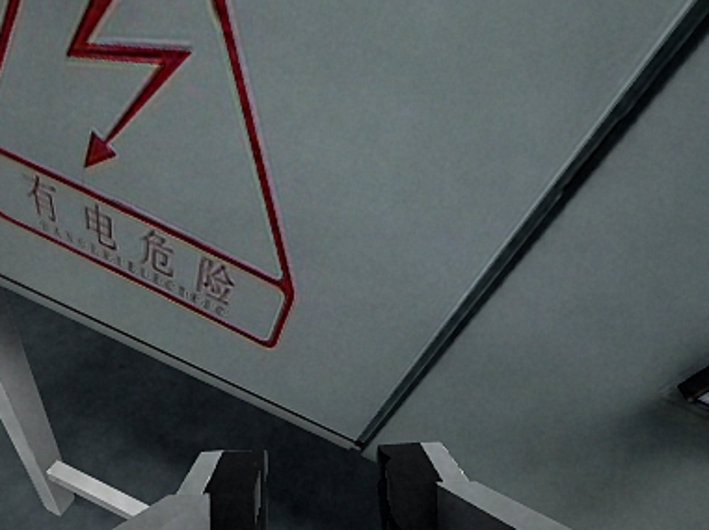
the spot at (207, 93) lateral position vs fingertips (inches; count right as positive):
-1.6
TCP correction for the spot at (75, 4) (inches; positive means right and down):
(-3.3, -5.5)
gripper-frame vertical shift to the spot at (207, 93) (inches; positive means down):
-4.3
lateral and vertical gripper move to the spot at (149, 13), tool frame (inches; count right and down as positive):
(-2.2, -5.2)
